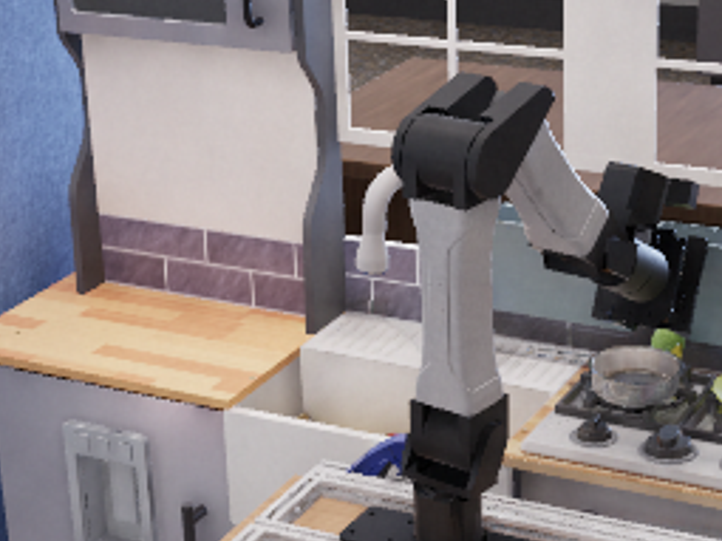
Query: What distance is the tap spout at [372, 213] from the camera at?
Result: 2.08 m.
Query: Camera distance of point [120, 516]?
Result: I'd estimate 2.31 m.
Query: Is point [216, 471] more distant from the camera than 1 m? (Y/N)
Result: Y.
